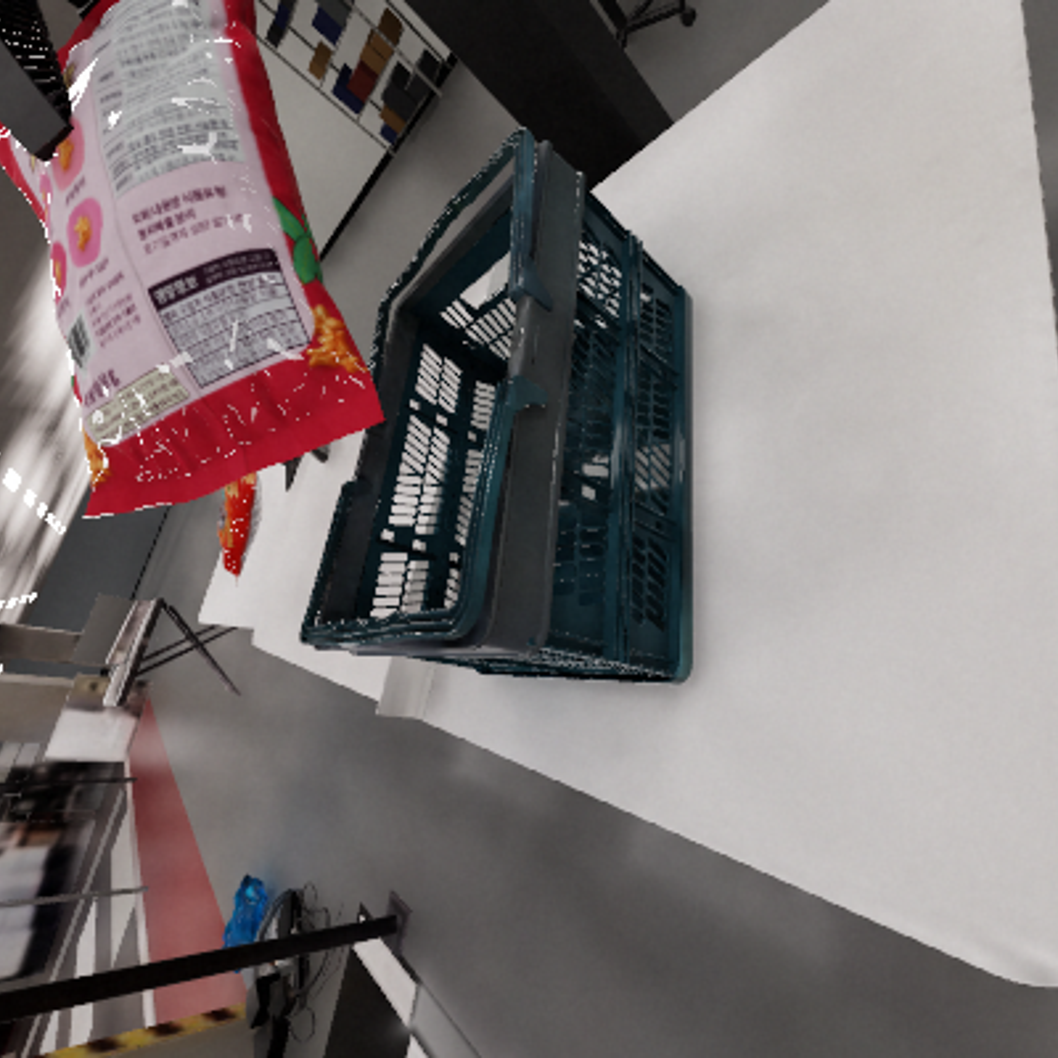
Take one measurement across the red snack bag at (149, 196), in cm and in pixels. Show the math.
True span ≈ 23.1 cm
Edge pixels: (91, 10), (238, 478)
Apparent span = √((238 − 91)² + (478 − 10)²) = 491 px
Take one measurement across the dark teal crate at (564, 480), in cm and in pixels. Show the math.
True span ≈ 32.2 cm
Edge pixels: (492, 676), (568, 164)
Apparent span = √((568 − 492)² + (676 − 164)²) = 518 px
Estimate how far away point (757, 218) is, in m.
0.363
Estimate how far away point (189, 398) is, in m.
0.212
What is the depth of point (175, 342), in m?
0.201
